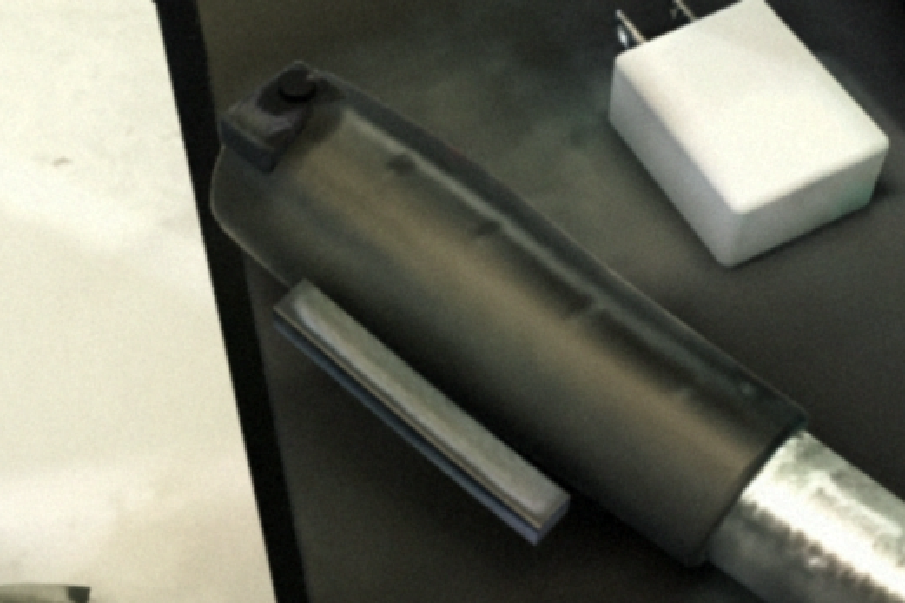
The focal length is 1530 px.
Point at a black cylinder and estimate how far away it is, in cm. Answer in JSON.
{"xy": [598, 391], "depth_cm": 26.3}
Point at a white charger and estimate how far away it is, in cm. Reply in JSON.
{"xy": [756, 110], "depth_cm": 30.7}
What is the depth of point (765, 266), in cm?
31.3
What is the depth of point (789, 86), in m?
0.309
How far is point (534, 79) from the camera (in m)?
0.345
